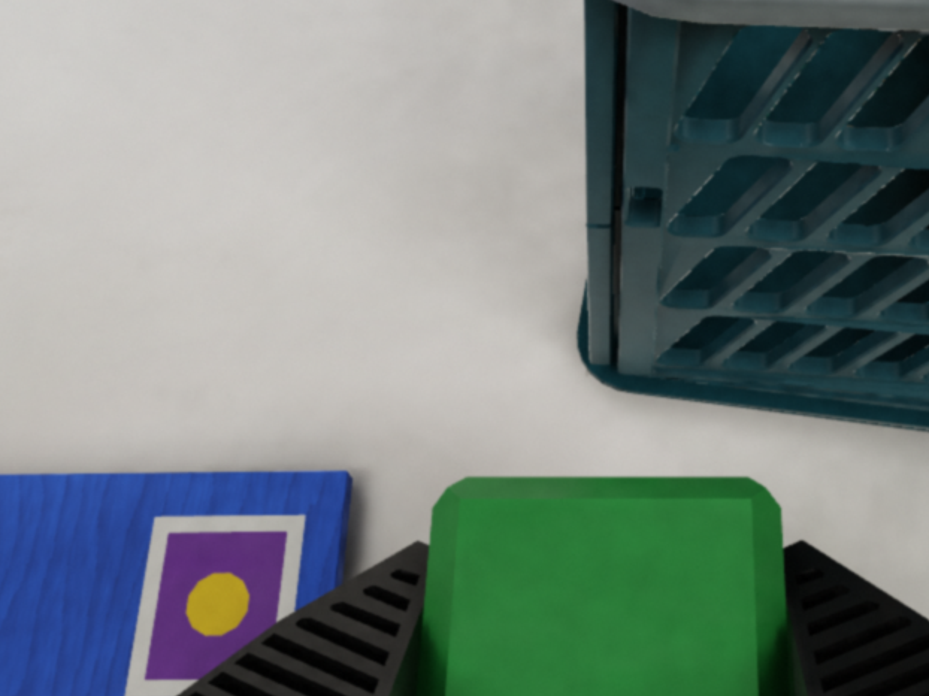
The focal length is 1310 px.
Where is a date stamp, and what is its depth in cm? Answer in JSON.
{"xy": [648, 659], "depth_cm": 15.3}
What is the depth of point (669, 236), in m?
0.20
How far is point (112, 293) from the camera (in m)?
0.27
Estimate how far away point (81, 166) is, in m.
0.28
